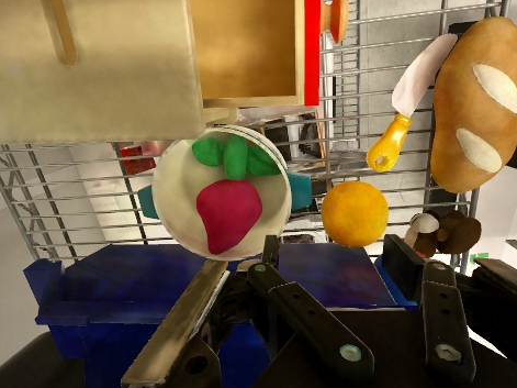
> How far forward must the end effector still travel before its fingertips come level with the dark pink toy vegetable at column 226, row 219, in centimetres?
7.3 cm.
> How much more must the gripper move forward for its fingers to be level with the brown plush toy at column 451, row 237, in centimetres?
7.9 cm.
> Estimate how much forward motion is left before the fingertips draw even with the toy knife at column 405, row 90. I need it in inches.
4.1 in.
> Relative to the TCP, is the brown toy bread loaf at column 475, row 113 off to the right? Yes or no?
Yes.
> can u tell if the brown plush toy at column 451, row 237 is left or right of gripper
Right.
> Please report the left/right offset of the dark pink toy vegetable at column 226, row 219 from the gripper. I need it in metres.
0.079 m left.
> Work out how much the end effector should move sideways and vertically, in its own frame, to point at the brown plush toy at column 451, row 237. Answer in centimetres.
13.4 cm right / 3.1 cm down.
